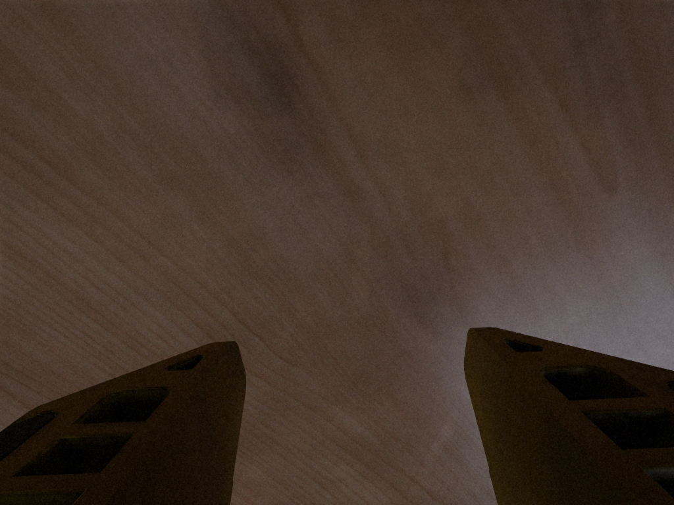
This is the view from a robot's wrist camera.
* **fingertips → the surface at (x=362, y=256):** 0.078 meters
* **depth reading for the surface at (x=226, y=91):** 0.136 meters
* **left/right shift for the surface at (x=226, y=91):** left by 0.039 meters
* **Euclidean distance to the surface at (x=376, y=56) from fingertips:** 0.091 meters
